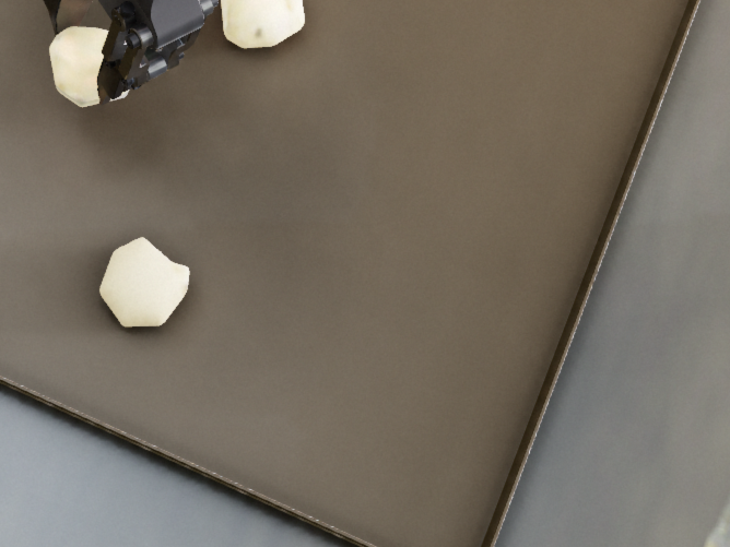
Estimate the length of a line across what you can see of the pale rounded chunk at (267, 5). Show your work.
Real size ≈ 3.9 cm
Edges: (222, 9), (302, 2)
Size in the image = √((302 - 222)² + (9 - 2)²) = 80 px
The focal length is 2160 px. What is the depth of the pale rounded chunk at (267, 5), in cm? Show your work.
Depth = focal length · real size / size in the image = 2160 · 3.9 / 80 = 105.3 cm
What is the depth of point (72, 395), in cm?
99.4
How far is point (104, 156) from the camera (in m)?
1.037
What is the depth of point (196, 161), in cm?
103.7
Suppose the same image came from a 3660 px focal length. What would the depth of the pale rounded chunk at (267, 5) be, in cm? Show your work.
Depth = focal length · real size / size in the image = 3660 · 3.9 / 80 = 178.4 cm
